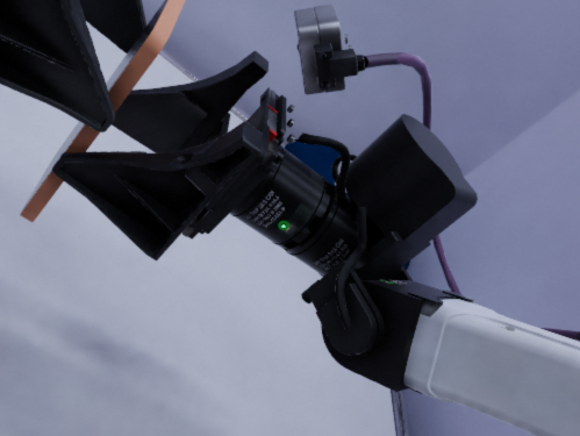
**How far is it from the flat rounded slab near (133, 73) over to pixel (568, 400)?
A: 0.28 m
B: 0.17 m**
A: 0.28 m

**Would pixel (560, 435) be farther from the viewpoint than pixel (119, 11)?
A: No
B: Yes**
A: No

**how much behind the flat rounded slab near (133, 73) is pixel (199, 226)
A: 0.12 m
B: 0.06 m**
B: 0.06 m

